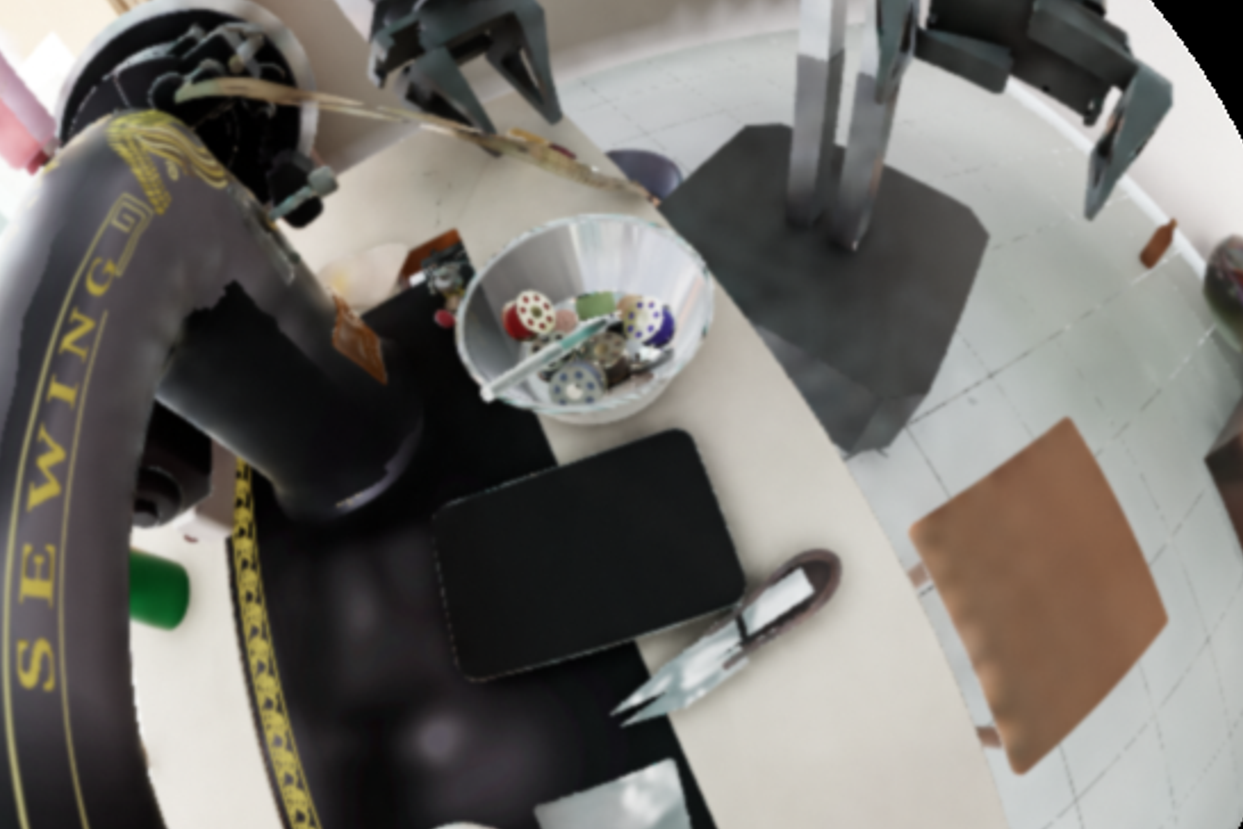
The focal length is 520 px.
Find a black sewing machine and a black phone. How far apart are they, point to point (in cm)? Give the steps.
Black sewing machine: at (313, 449), depth ≈ 19.6 cm
Black phone: at (542, 591), depth ≈ 18.0 cm
Offset across the image ≈ 11.0 cm
Depth offset = 19.6 − 18.0 = 1.6 cm
Distance = √(offset across the image² + depth offset²) = √(11.0² + 1.6²) = 11.1 cm
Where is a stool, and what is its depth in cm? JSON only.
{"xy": [1048, 584], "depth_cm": 36.8}
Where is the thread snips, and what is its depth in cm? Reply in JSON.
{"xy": [820, 570], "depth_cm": 16.6}
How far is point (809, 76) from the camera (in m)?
0.543
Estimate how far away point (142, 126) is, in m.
0.088
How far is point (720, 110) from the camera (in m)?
1.388
